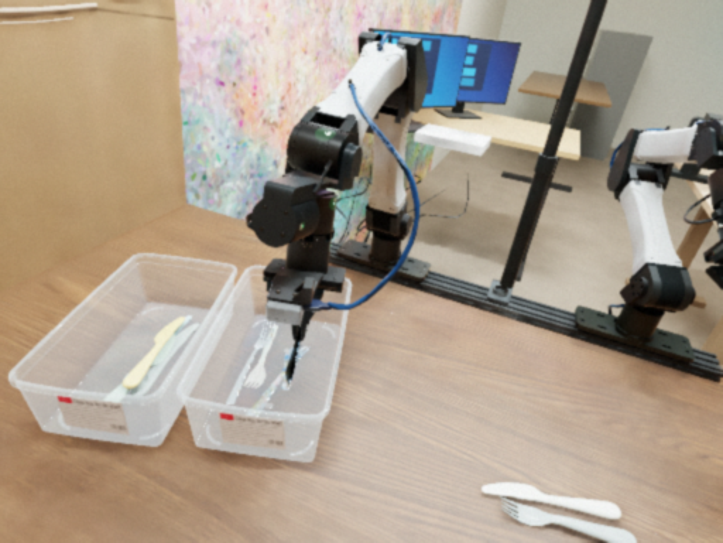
Question: Could you estimate how far the yellow knife at [167, 334] is from the camera in metres? No need to be exact.
Answer: Estimated at 0.73 metres.

Question: Measure the straight-line distance from the silver fork at [294, 361] to the white knife at [518, 494]. Use metres. No need to be exact.
Answer: Just about 0.33 metres.

Question: Which is further into the scene, the white knife at [518, 494] or point [134, 152]?
Answer: Point [134, 152] is deeper.

